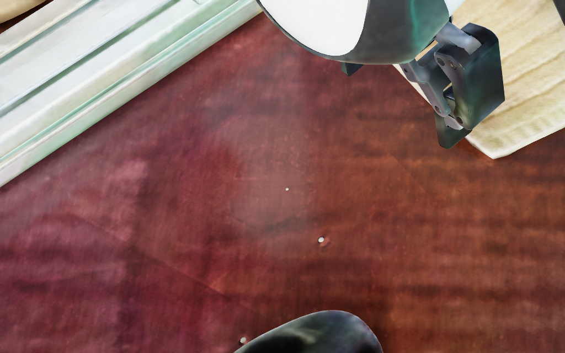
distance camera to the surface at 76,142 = 116 cm.
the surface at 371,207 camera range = 110 cm.
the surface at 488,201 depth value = 110 cm.
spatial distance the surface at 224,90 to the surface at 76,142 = 10 cm.
